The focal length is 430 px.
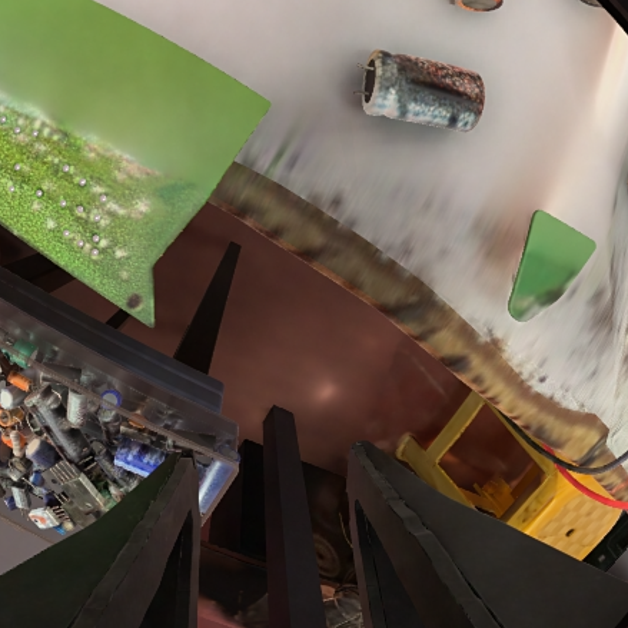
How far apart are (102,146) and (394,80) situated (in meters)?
0.071

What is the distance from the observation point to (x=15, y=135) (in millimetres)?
87

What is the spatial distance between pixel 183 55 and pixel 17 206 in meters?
0.059

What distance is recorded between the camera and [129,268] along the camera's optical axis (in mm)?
102

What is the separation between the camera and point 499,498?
1.162m

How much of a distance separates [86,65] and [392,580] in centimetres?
13.8

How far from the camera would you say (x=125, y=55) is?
8.6 centimetres

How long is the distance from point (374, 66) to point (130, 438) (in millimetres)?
190

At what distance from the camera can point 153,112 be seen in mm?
91

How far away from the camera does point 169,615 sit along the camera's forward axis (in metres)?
0.067

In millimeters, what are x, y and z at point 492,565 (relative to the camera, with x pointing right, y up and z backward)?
(22, -30, -43)

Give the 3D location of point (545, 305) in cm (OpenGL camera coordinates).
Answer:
(7.2, 0.2, -12.0)

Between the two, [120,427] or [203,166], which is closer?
[203,166]

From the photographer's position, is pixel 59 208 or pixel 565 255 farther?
pixel 565 255

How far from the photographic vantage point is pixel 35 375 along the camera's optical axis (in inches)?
7.75

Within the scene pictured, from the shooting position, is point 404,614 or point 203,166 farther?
point 203,166

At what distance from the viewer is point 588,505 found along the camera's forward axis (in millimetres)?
706
